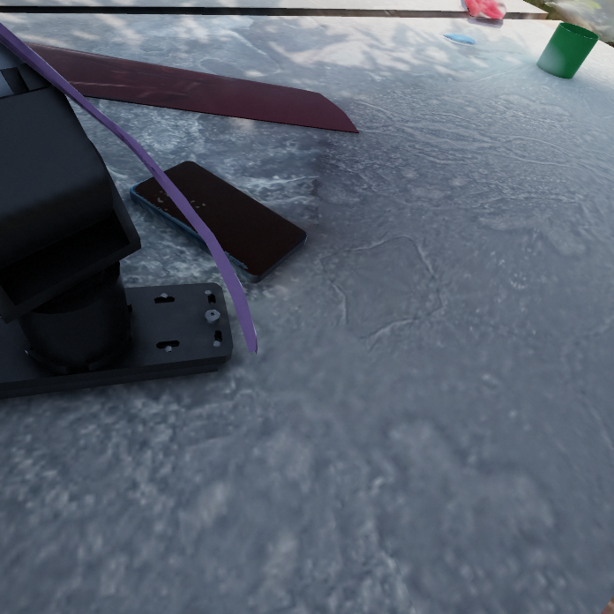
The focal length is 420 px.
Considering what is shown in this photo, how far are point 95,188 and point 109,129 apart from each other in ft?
0.10

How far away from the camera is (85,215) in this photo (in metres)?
0.21

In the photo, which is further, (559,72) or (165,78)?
(559,72)

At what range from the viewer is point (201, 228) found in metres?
0.21

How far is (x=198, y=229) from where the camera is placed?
20.8 cm

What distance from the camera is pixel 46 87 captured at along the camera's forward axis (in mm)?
187

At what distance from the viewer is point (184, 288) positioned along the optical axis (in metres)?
0.32

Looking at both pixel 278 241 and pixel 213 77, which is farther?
pixel 213 77

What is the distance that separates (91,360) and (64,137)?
133mm

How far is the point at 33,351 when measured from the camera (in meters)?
0.25

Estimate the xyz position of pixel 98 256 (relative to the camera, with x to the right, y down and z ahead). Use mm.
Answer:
(-118, -29, 230)

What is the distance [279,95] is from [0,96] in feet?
1.63

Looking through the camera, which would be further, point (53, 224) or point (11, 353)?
point (11, 353)

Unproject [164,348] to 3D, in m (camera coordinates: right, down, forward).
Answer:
(-0.101, 0.029, 0.289)

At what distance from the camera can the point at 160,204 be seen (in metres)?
0.40

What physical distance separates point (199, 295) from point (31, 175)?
5.89 inches

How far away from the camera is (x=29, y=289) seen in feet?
0.68

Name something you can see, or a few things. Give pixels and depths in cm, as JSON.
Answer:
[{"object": "green container", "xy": [569, 54], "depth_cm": 93.3}, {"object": "loose maroon fan blade", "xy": [205, 87], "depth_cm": 58.0}]
